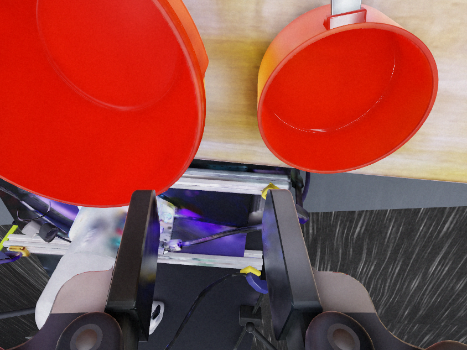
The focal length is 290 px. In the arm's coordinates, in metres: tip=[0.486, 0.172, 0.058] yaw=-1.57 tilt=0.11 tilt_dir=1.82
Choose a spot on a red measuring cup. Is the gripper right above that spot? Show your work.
Red measuring cup: pixel (337, 66)
Spot straight below the gripper: (229, 61)
Error right in the image ≈ 0.067 m
Error up in the image ≈ 0.001 m
Image right, in the arm's axes = (cos(yaw), sin(yaw)) = (cos(-1.57), sin(-1.57)) = (0.001, -1.000)
Image up, in the arm's axes = (-sin(yaw), cos(yaw)) = (1.000, 0.001)
Move = error right × image right + error up × image up = 0.067 × (0.001, -1.000) + 0.001 × (1.000, 0.001) = (0.001, -0.067) m
Target = tip + move = (0.486, 0.172) + (0.001, -0.067) = (0.487, 0.105) m
Distance to move = √(0.001² + (-0.067)²) = 0.067 m
Lined up (within 0.02 m)? 0.067 ≥ 0.02, so no
